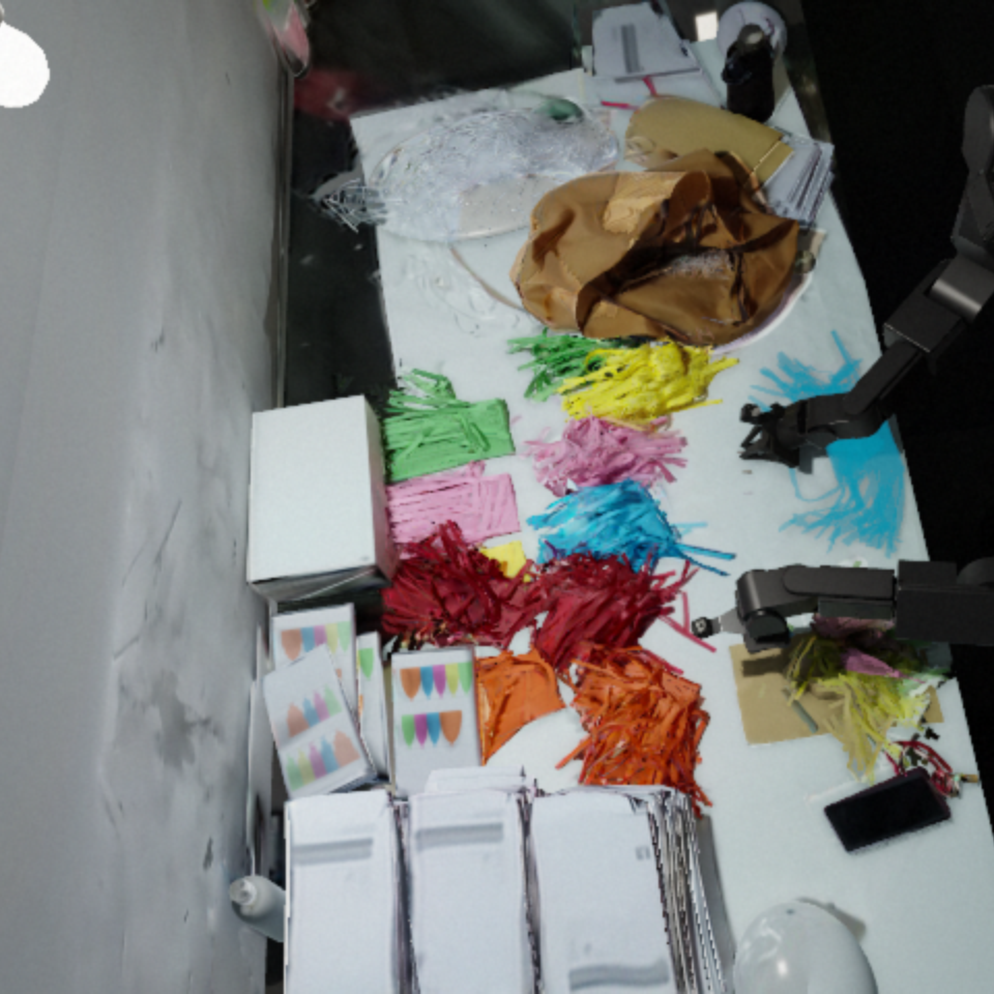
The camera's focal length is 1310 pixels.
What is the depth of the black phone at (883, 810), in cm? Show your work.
Physical size ≈ 19.2 cm
Opposite edges: (832, 830), (952, 785)
Size in the image = √((952 − 832)² + (830 − 785)²) = 128 px
Distance = focal length × physical size / size in the image = 1310 × 19.2 / 128 = 196.5 cm
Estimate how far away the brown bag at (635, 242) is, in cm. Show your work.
Physical size ≈ 50.4 cm
Opposite edges: (528, 236), (796, 252)
Size in the image = √((796 − 528)² + (252 − 236)²) = 268 px
Distance = focal length × physical size / size in the image = 1310 × 50.4 / 268 = 246.4 cm
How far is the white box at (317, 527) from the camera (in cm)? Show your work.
Physical size ≈ 36.2 cm
Opposite edges: (309, 404), (322, 596)
Size in the image = √((322 − 309)² + (596 − 404)²) = 192 px
Distance = focal length × physical size / size in the image = 1310 × 36.2 / 192 = 247.0 cm
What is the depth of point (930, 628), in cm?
179.5
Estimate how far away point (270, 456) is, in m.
2.401
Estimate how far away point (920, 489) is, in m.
2.742
